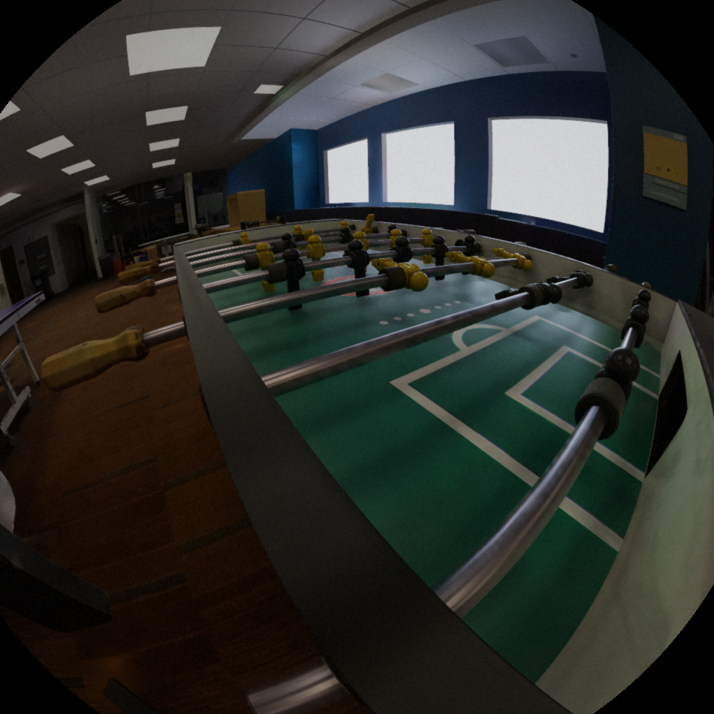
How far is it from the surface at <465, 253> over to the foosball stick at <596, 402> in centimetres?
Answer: 64.1
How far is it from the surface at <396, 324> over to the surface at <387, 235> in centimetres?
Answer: 56.0
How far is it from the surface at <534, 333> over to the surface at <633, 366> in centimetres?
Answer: 31.4
